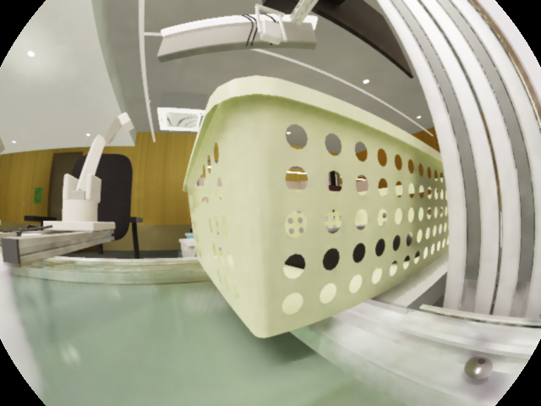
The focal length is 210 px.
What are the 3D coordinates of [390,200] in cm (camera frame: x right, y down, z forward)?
(6.0, -0.1, 9.2)

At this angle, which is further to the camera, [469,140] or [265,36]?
[265,36]

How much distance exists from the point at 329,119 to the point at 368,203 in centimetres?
3.9

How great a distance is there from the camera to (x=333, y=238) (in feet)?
0.243

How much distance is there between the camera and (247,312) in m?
0.068

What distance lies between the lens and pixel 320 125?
2.77 inches

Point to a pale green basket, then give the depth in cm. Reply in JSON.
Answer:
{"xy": [273, 308], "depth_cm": 6.4}

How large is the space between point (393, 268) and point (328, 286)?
0.191 feet

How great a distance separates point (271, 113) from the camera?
62 mm

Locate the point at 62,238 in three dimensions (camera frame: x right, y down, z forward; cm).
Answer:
(-31.0, 5.3, 19.6)

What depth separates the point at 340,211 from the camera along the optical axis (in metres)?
0.075

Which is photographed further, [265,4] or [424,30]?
[265,4]

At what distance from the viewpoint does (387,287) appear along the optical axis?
95 mm

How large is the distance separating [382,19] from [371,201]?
0.811m

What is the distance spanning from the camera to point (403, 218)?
9.8 cm

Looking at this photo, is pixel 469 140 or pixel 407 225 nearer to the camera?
pixel 469 140

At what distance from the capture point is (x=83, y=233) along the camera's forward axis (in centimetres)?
27.5

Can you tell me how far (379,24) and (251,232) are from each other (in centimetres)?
74.4
